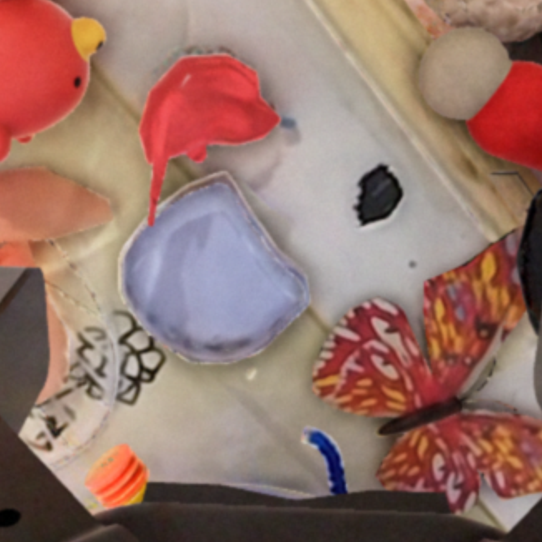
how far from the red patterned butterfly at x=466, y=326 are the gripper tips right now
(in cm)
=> That's about 29 centimetres.
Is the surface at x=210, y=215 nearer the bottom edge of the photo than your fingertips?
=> No.
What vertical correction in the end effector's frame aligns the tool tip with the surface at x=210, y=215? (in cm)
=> In the end effector's frame, the vertical correction needed to align with the surface at x=210, y=215 is 6 centimetres down.
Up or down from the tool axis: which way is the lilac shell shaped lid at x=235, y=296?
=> In gripper coordinates, pointing straight at the lilac shell shaped lid at x=235, y=296 requires the gripper to move down.
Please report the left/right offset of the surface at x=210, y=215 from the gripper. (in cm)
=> That's 4 centimetres left.
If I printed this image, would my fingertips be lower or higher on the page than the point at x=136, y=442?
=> In the image, the fingertips appear higher than the point at x=136, y=442.
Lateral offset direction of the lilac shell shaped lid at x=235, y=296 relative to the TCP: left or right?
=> It's left for the lilac shell shaped lid at x=235, y=296.
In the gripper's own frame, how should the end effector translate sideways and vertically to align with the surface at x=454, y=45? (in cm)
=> The in-plane displacement from the gripper axis to the surface at x=454, y=45 amounts to 7 centimetres right and 2 centimetres up.
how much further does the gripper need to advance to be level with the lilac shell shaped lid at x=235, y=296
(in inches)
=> 10 inches along the approach axis.
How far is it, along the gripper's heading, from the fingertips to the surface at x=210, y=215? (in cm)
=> Roughly 24 centimetres ahead of the tips.
